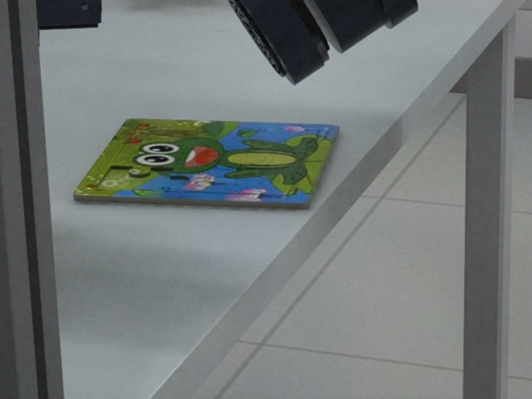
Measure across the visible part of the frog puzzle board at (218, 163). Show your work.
True size ≈ 15.0 cm
Endpoints: (97, 160), (325, 167)
Apparent size = √((325 - 97)² + (167 - 160)²) = 228 px
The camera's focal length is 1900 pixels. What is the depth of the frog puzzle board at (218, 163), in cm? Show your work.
Distance = focal length × true size / apparent size = 1900 × 15.0 / 228 = 125.0 cm
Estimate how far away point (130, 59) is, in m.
1.468
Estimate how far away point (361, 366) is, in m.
2.627
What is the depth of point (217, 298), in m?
1.042
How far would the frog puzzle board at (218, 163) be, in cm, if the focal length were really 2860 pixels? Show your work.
Distance = focal length × true size / apparent size = 2860 × 15.0 / 228 = 188.2 cm
